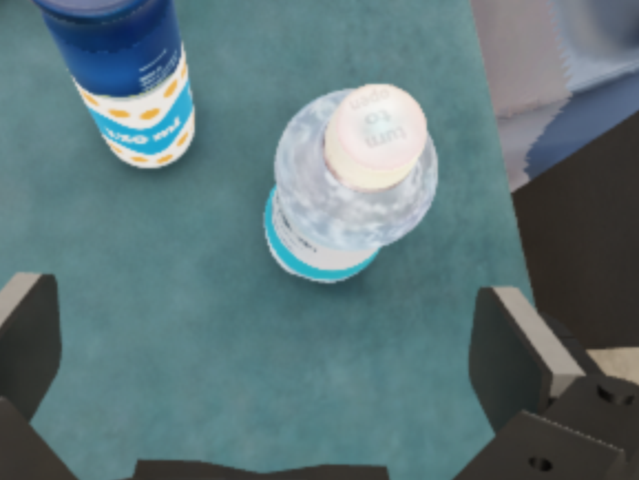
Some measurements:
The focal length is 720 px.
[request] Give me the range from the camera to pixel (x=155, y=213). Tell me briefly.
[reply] Close to 37.7cm.
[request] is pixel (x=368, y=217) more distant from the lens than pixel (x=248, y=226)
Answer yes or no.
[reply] No
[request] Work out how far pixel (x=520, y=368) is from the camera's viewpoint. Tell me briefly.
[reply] 12.3cm from the camera.
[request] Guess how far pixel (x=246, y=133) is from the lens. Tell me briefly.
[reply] It's about 39.1cm away.
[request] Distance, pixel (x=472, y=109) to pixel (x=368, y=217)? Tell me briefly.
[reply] roughly 18.5cm
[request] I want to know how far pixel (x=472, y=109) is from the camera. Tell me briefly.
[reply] 40.8cm or so.
